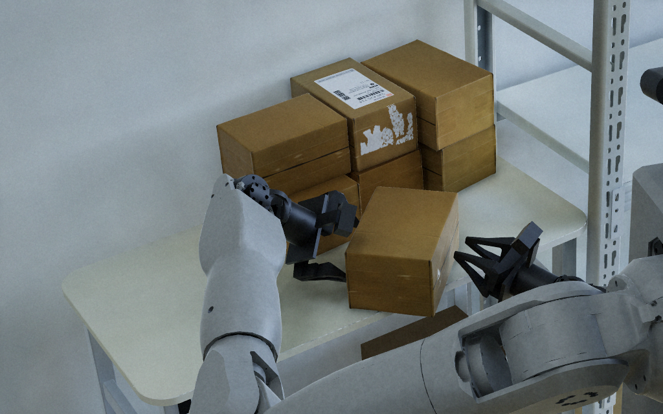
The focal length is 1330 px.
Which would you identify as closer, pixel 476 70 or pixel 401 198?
pixel 401 198

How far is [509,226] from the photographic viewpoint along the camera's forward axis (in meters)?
2.162

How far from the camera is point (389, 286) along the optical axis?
195.8cm

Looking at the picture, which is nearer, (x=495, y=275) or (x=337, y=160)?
(x=495, y=275)

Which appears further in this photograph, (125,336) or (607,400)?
(607,400)

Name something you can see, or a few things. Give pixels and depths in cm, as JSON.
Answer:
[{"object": "brown cardboard parcel", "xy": [390, 231], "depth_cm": 198.4}]

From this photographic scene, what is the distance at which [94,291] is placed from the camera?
2096 millimetres

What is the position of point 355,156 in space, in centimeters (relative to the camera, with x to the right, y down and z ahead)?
(3.8, -8.0, 213.4)

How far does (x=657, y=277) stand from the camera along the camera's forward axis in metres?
1.356

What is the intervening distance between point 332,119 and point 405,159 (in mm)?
163

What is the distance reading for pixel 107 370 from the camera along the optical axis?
2.236 metres

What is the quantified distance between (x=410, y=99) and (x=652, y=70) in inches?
30.73

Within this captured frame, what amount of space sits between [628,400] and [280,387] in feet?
1.389

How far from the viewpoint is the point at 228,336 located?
1.666 metres

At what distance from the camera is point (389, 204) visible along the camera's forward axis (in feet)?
6.723

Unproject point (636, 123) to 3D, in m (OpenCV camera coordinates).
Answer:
(0.526, -0.144, 2.298)

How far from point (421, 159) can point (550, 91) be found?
0.356 metres

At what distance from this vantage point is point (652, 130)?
89.47 inches
